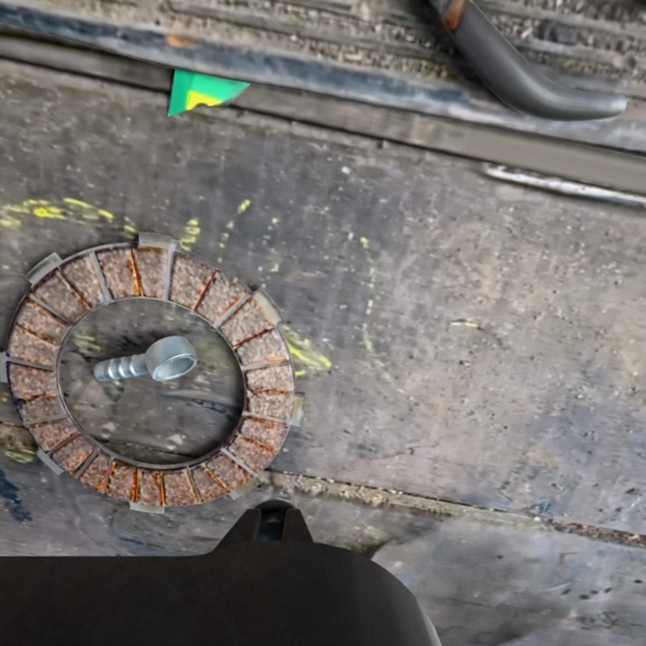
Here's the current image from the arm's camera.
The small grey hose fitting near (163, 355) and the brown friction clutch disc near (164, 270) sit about 29 millimetres from each other.
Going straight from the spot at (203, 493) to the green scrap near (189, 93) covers 146 millimetres.
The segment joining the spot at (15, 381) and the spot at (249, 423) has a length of 88 millimetres.
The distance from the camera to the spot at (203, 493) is 175 millimetres.
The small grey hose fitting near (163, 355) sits 144 millimetres from the camera.
